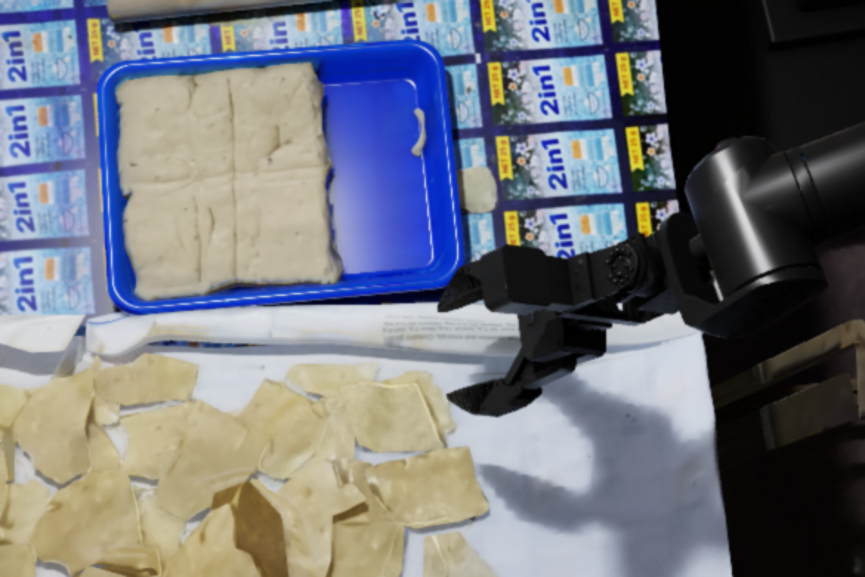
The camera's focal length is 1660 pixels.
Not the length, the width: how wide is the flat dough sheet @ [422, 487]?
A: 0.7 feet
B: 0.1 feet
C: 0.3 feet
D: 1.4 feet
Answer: C
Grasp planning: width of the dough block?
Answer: 0.6 feet
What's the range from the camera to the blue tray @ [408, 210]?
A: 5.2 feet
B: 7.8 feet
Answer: A
